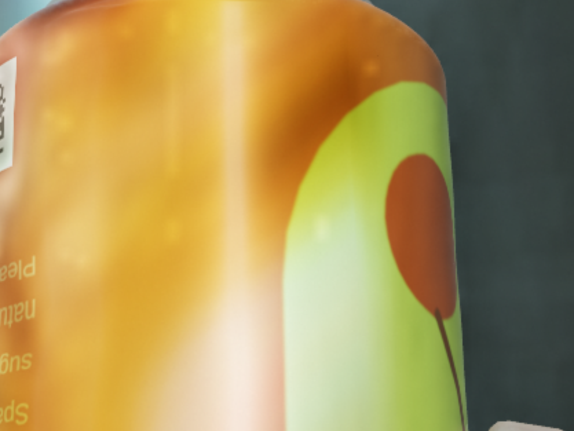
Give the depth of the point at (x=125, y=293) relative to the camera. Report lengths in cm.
17.8
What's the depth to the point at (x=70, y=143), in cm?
18.7
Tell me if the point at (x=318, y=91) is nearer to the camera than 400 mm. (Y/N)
Y
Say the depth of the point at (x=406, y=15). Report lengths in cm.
27.6
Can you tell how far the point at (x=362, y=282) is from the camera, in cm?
18.4
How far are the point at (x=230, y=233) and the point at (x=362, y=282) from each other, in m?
0.017
